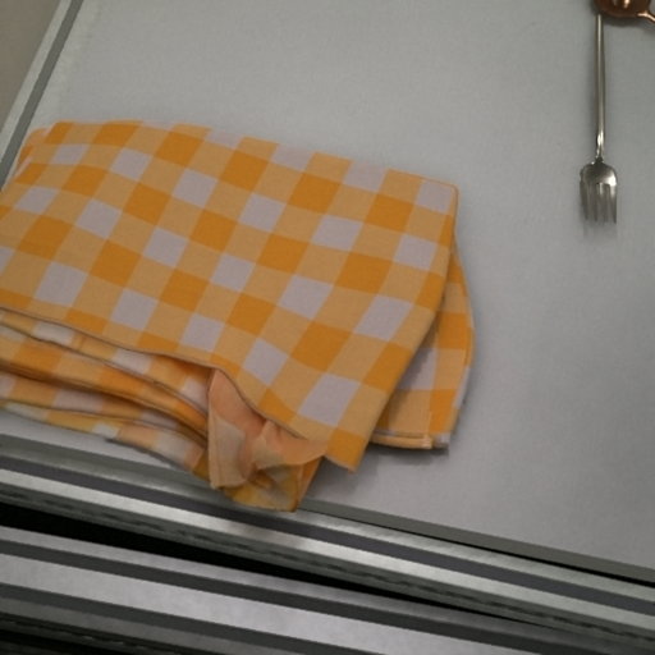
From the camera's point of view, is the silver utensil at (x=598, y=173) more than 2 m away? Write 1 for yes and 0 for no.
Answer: 0
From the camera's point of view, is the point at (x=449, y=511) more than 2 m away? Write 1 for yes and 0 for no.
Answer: 0
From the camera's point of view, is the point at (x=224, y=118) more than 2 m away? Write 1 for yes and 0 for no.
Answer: 0
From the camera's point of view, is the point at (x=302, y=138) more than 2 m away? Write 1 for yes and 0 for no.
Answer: 0
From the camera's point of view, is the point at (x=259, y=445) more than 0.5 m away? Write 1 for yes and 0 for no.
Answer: 1
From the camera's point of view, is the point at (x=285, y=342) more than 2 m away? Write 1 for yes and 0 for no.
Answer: 0
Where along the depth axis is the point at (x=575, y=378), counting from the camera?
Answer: ~1.148 m
